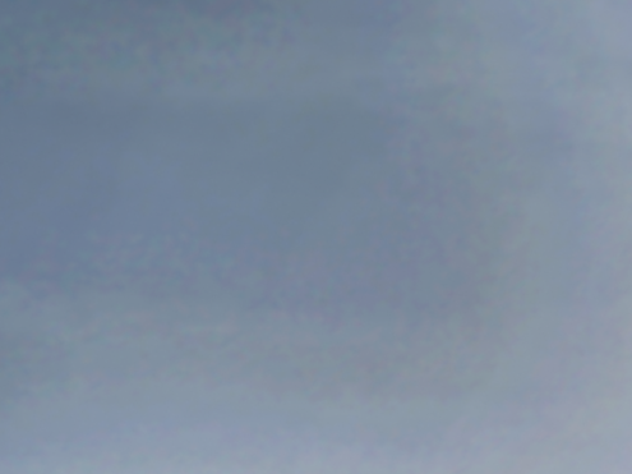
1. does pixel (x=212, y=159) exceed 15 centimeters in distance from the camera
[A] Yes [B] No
[B]
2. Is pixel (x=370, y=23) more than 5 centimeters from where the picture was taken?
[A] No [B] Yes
[B]
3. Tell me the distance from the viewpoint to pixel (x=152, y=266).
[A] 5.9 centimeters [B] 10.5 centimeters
[B]
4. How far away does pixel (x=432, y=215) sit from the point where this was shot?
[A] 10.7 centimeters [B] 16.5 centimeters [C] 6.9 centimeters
[A]
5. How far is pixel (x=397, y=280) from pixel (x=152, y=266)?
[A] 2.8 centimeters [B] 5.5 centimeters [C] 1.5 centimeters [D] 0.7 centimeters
[A]
